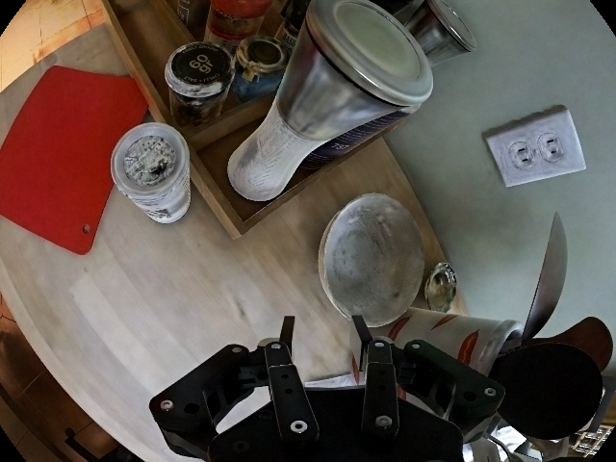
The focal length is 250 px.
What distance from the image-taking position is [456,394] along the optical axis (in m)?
0.069

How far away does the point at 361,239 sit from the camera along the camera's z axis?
0.301m

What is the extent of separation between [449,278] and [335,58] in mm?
387

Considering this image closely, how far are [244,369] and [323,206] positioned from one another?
213 mm

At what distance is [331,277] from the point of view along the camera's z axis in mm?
269

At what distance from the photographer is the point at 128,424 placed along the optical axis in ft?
0.538

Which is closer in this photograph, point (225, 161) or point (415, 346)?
point (415, 346)

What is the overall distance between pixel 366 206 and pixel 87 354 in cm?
34.7

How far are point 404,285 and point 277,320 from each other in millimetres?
159

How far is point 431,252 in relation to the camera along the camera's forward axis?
369 millimetres

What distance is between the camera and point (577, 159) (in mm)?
145

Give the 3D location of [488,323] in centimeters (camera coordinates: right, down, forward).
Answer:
(17.0, 8.7, 18.2)

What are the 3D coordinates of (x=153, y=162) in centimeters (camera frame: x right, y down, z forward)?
(-8.9, -4.0, 12.2)

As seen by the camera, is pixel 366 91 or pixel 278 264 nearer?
pixel 366 91

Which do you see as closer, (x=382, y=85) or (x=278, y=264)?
(x=382, y=85)

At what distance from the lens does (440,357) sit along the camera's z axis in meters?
0.095

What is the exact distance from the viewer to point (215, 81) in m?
0.152
